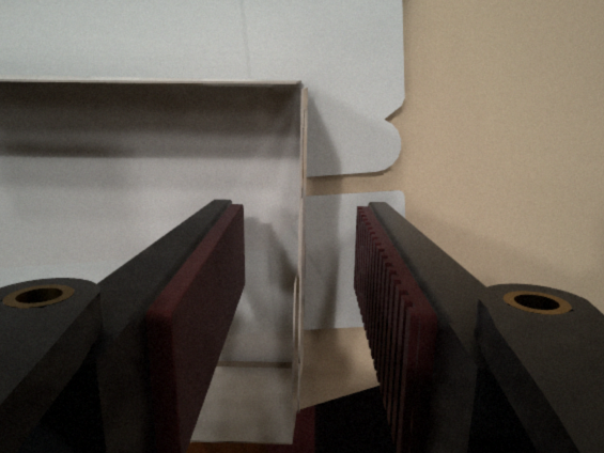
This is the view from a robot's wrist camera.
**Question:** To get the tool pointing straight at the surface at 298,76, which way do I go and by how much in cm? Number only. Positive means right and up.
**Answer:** 0.0, 4.2

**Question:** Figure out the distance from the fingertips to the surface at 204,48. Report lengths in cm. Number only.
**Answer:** 6.0

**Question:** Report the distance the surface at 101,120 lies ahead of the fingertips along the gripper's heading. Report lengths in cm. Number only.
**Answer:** 2.3

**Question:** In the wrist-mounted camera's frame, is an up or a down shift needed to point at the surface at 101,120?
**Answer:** up

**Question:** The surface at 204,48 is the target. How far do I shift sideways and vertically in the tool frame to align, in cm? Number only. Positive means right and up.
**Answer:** -2.5, 4.9

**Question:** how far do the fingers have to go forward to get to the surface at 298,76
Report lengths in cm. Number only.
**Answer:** 2.2

